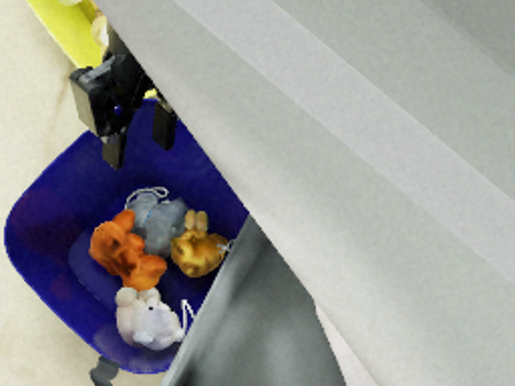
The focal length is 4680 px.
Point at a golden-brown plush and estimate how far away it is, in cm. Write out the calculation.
Position in the image: (200, 260)
Opposite edges: (183, 232), (218, 265)
Apparent size = √((218 − 183)² + (265 − 232)²) = 48 px
Physical size ≈ 4.1 cm
Distance from the camera = focal length × physical size / apparent size = 4680 × 4.1 / 48 = 399.8 cm
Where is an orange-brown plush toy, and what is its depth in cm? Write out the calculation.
Position in the image: (127, 252)
Opposite edges: (104, 221), (147, 289)
Apparent size = √((147 − 104)² + (289 − 221)²) = 80 px
Physical size ≈ 6.7 cm
Distance from the camera = focal length × physical size / apparent size = 4680 × 6.7 / 80 = 391.9 cm
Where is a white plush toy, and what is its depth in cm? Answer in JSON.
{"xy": [141, 312], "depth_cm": 385.0}
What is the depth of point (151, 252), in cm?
389.4
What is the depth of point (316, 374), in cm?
366.3
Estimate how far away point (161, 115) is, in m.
3.831
